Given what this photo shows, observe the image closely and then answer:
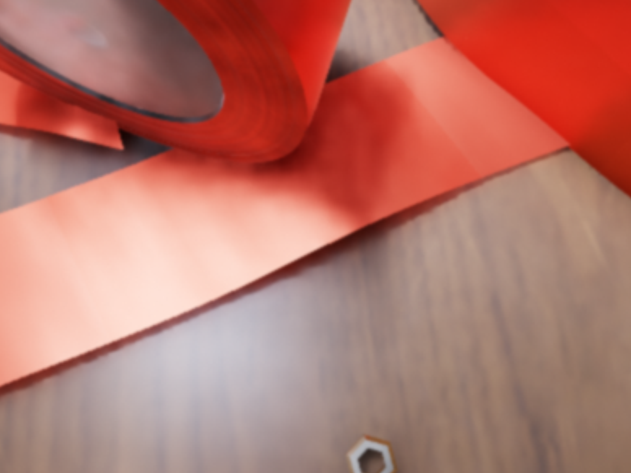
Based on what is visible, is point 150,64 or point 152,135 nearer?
point 150,64

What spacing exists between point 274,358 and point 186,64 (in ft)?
0.21

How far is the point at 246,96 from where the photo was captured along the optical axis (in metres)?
0.10

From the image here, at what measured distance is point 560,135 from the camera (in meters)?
0.14

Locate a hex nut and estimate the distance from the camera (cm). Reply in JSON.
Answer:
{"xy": [387, 462], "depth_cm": 12.3}

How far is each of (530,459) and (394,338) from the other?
0.124ft

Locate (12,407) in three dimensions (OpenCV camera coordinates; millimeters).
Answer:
(-65, 37, 134)

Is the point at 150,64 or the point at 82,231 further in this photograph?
the point at 82,231

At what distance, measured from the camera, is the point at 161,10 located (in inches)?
3.63

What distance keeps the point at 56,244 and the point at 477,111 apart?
105 mm

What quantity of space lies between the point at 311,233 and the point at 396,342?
0.102 feet

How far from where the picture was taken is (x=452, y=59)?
0.15 metres

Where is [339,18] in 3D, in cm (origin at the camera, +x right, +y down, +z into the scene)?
(0.4, -3.9, 10.5)

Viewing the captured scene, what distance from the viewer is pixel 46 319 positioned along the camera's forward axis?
136 millimetres

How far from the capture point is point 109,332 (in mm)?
135

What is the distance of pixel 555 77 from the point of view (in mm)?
136

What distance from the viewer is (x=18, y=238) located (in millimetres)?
143
